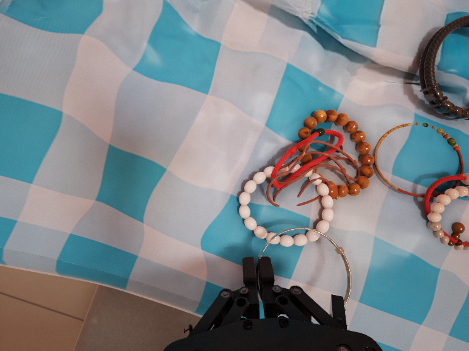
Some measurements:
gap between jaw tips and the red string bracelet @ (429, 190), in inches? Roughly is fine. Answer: about 5 inches
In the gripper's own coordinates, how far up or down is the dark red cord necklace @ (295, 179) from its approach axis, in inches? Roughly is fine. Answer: up by 2 inches
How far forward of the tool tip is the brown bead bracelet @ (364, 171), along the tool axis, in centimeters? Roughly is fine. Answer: about 5 centimeters
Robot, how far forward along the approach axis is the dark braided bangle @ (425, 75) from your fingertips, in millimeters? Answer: about 65 millimeters
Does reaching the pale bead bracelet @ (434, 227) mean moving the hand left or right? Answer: right
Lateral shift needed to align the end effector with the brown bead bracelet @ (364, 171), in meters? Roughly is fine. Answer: right by 0.09 meters
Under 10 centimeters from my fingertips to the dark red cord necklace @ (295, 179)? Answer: yep
